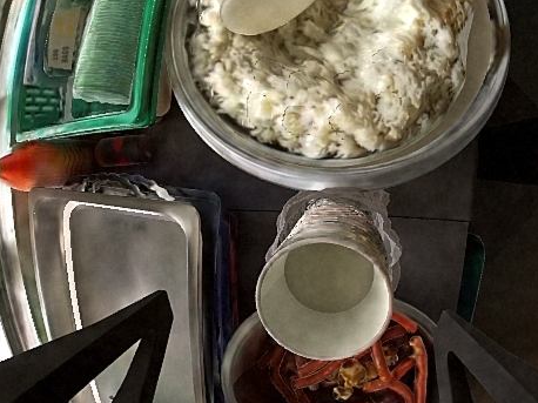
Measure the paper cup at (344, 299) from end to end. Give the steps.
Real size ≈ 8.8 cm
Opposite edges: (256, 299), (393, 299)
Size in the image = 393 − 256 = 137 px
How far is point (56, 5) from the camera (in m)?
0.297
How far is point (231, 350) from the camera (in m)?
0.446
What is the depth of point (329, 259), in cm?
24.5
